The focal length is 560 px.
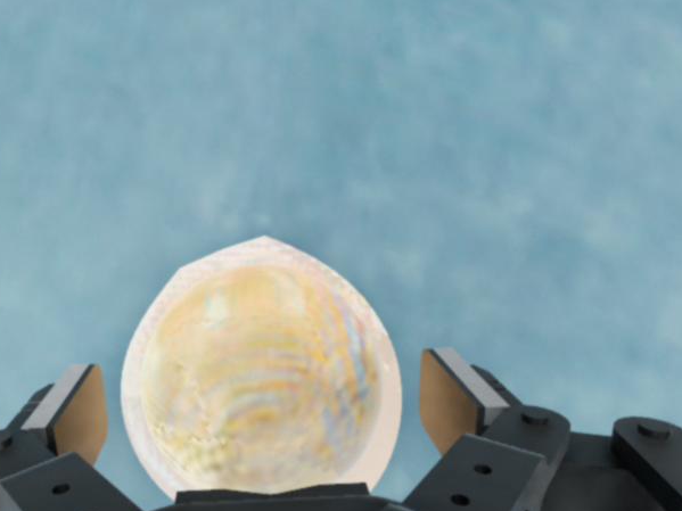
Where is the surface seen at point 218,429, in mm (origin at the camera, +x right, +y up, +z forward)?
(-29, -40, 122)

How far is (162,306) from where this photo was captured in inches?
7.08

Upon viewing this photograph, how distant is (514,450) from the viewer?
0.09 m

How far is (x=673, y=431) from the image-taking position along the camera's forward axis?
0.350 ft

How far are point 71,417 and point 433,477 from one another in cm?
7.9

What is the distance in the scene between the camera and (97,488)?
73mm

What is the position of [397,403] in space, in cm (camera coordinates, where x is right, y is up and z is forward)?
(1.7, -4.9, 18.4)

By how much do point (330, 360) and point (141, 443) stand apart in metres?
0.08

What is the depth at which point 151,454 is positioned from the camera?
16.8 cm

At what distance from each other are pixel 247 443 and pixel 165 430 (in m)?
0.02

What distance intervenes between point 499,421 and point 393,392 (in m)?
0.08

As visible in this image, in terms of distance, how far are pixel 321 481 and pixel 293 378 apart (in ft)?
0.10

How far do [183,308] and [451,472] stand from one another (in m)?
0.08

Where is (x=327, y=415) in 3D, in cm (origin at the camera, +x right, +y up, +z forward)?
(-0.4, -3.7, 12.7)

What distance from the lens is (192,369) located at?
4.90 inches

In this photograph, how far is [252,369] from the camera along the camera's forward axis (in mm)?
123

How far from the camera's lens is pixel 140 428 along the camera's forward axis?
0.555ft

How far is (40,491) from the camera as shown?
7.2 centimetres
